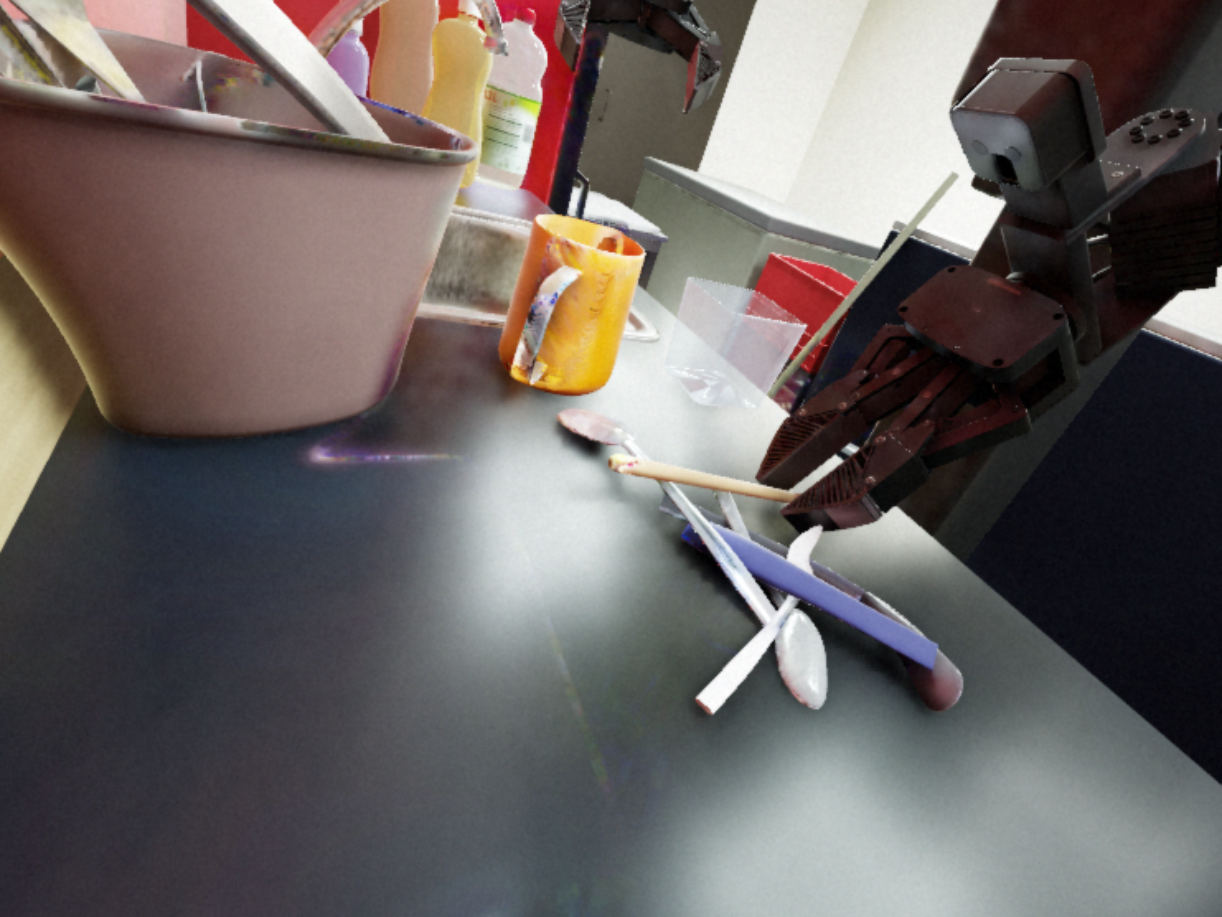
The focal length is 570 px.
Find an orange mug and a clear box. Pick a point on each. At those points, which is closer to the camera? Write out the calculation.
Orange mug: at (579, 352), depth: about 37.2 cm
Clear box: at (726, 363), depth: about 43.2 cm
Comparison: 37.2 < 43.2
Answer: orange mug
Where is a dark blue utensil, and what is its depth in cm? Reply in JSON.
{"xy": [769, 574], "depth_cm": 27.6}
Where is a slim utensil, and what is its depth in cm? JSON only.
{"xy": [930, 685], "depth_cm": 24.7}
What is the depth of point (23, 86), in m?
0.130
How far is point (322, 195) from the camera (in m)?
0.209
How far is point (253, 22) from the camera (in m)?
0.154
